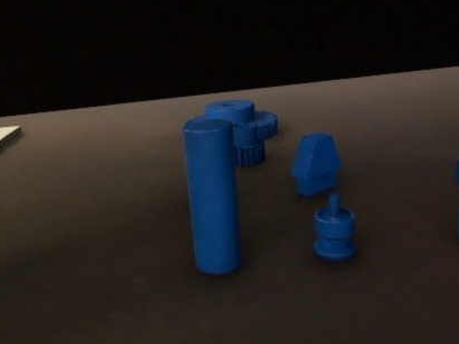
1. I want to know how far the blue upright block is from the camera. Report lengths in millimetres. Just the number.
208
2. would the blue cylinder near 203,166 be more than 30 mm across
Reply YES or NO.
NO
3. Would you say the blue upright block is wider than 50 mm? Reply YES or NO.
NO
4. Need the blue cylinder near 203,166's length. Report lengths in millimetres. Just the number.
51
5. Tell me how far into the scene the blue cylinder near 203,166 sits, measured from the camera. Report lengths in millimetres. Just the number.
146
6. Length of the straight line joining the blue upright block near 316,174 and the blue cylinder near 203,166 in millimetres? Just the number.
81
